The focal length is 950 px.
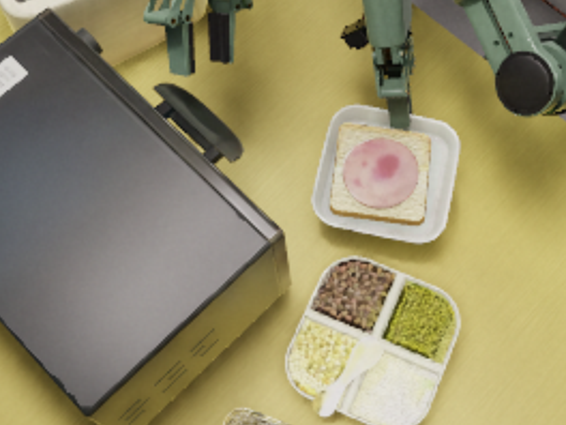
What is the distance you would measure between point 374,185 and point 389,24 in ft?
0.602

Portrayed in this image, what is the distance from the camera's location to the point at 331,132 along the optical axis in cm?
108.1

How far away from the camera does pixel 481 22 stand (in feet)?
2.923

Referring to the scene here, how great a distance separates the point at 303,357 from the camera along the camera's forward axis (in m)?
1.027

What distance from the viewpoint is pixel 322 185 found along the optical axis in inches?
42.04

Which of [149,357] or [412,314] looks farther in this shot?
[412,314]

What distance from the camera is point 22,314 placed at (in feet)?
2.875

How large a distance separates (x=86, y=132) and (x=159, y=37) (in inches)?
10.66

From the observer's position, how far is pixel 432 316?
40.77 inches

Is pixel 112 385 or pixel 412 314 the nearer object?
pixel 112 385

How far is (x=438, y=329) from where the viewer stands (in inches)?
40.59

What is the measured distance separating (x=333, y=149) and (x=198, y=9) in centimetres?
25.3

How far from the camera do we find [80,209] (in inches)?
35.79

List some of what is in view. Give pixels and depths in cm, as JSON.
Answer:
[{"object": "black toaster oven", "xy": [63, 256], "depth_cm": 89.4}, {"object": "white square plate", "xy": [440, 179], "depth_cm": 107.3}, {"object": "white divided tray", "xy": [399, 282], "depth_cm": 105.0}, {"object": "bread slice", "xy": [412, 217], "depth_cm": 104.2}, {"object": "white scoop", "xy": [363, 357], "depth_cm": 102.1}, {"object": "pink ham slice", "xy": [393, 179], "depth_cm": 105.5}]

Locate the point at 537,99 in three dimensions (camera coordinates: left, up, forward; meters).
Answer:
(-0.237, 0.105, 0.867)

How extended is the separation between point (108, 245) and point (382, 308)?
0.317 meters

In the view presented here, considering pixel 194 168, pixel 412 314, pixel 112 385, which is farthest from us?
pixel 412 314

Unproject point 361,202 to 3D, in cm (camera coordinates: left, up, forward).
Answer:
(-8.7, 1.1, 104.7)
